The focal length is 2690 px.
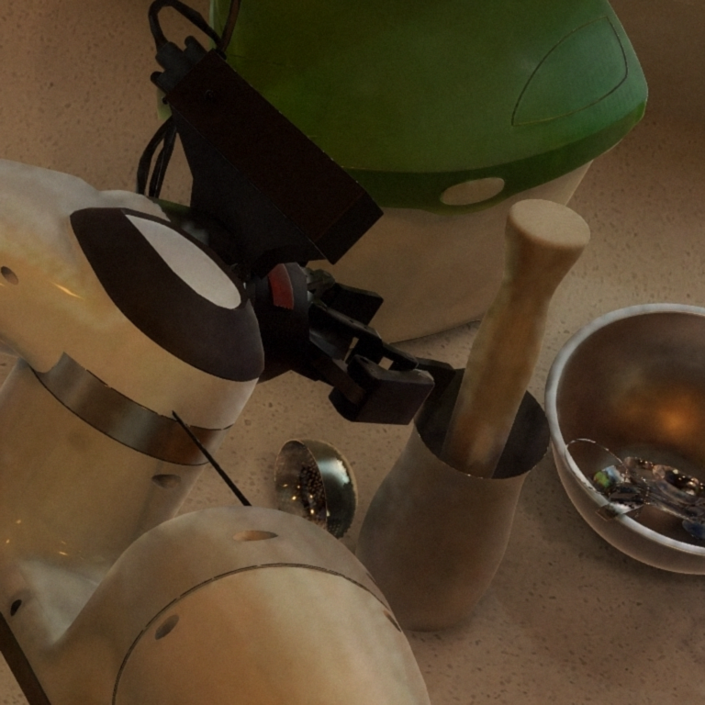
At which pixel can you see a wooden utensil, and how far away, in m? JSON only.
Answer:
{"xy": [544, 230], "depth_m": 1.455}

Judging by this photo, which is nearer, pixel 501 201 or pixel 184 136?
pixel 184 136

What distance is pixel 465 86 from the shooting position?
159.7cm

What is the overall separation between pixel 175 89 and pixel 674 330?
1.689 feet

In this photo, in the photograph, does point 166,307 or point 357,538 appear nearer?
point 166,307

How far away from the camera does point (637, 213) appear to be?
1885mm

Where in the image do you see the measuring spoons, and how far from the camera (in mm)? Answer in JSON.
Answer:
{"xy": [684, 484], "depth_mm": 1735}

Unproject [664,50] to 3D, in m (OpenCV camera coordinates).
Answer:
(0.221, -0.214, 1.909)

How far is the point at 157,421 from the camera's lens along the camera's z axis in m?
1.147

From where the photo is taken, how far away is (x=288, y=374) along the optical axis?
1725mm

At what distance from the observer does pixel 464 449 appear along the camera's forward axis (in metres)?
1.540

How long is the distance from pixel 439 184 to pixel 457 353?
0.219 m

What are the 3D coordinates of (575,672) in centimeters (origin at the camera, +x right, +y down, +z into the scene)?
(13.4, 19.3, 162.7)

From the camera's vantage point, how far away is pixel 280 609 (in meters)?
0.916

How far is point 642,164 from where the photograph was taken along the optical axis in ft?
6.288

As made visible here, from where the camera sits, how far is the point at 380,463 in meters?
1.695

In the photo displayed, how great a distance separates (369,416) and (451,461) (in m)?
0.213

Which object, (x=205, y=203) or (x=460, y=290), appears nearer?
(x=205, y=203)

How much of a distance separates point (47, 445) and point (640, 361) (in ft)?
2.205
